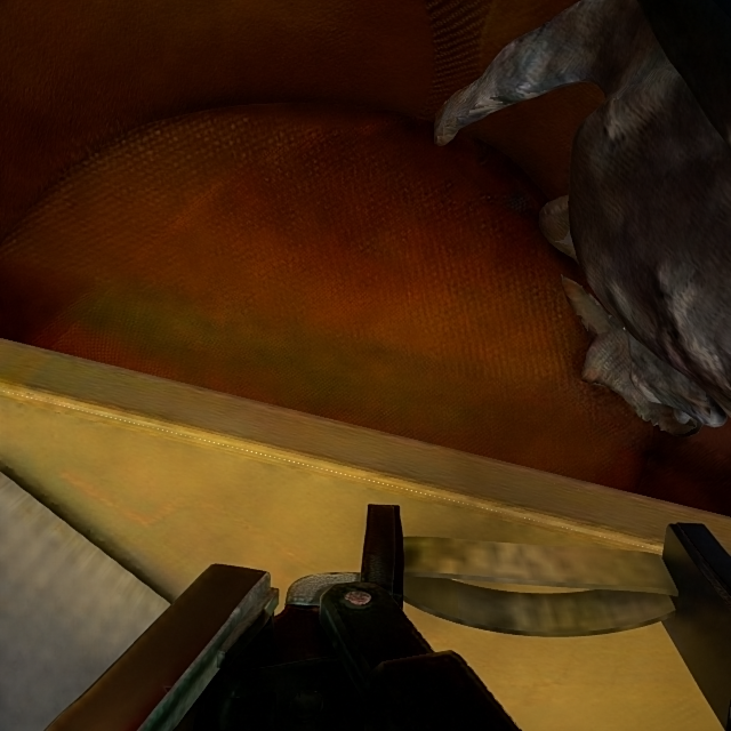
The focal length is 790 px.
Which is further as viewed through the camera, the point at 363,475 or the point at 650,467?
the point at 650,467

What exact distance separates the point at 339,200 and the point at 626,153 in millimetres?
262

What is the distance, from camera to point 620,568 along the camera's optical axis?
157mm

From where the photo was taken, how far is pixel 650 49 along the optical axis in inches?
8.99

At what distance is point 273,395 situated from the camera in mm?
530

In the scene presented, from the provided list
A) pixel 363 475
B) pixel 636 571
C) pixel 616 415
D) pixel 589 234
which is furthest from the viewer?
pixel 616 415

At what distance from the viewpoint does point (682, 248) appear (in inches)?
8.94

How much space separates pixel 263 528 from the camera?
0.721 feet

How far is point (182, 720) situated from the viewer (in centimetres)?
9.3

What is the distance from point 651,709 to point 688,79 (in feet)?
0.637

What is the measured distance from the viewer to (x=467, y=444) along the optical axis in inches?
21.05

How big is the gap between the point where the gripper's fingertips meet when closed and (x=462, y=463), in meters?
0.066

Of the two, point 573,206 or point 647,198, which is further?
point 573,206

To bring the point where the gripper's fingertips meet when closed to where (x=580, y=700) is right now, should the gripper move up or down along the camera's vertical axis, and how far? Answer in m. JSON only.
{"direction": "down", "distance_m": 0.060}

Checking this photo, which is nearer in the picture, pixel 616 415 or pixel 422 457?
pixel 422 457

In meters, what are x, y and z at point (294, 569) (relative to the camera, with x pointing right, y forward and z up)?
(-0.020, 0.224, -0.058)

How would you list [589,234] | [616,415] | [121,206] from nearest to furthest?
[589,234], [121,206], [616,415]

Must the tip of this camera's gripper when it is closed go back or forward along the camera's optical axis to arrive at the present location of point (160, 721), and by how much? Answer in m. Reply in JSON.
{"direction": "back", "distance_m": 0.082}

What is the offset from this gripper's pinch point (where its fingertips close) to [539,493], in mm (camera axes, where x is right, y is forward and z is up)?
(16, 58, 3)

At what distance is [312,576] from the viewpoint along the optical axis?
0.137 meters

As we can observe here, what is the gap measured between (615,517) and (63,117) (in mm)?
373

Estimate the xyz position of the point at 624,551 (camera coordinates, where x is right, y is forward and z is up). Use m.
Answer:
(0.054, 0.163, -0.038)

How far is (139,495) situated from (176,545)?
0.059ft

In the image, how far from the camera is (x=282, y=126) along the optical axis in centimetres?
47.2

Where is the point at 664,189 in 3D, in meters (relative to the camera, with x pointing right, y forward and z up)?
(0.085, 0.224, 0.050)

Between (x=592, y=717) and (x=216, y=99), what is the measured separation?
0.397m

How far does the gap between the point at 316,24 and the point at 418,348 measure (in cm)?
20.8
